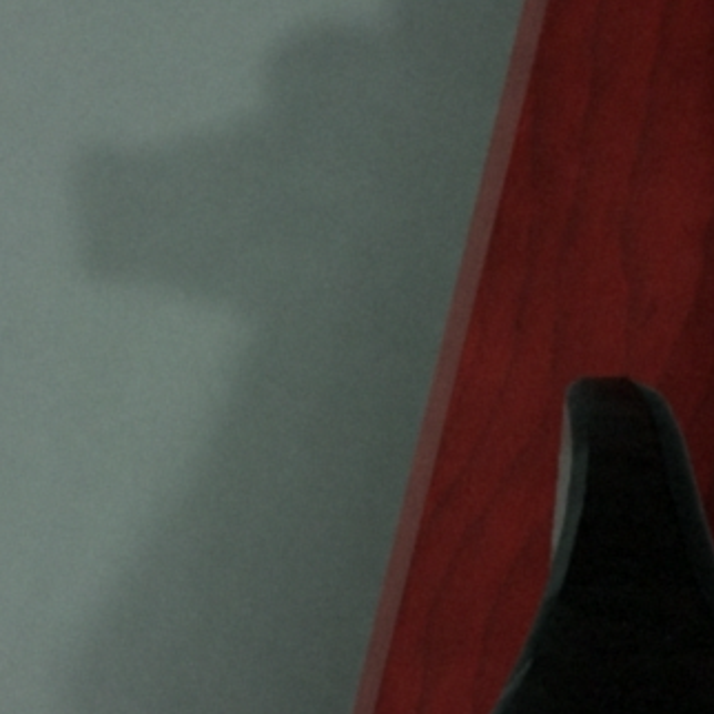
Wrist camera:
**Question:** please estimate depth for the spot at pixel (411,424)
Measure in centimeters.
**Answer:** ~25.3 cm.

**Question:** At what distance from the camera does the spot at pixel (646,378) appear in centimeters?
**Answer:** ~14.4 cm.

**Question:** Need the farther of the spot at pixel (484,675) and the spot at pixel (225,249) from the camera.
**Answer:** The spot at pixel (225,249).

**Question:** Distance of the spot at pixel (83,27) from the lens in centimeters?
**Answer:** ~23.4 cm.

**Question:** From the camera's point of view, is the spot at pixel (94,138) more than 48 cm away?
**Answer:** No.

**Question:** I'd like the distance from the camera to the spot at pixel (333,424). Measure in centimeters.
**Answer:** ~25.3 cm.

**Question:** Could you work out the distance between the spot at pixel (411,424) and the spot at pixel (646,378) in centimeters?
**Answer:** ~11.2 cm.

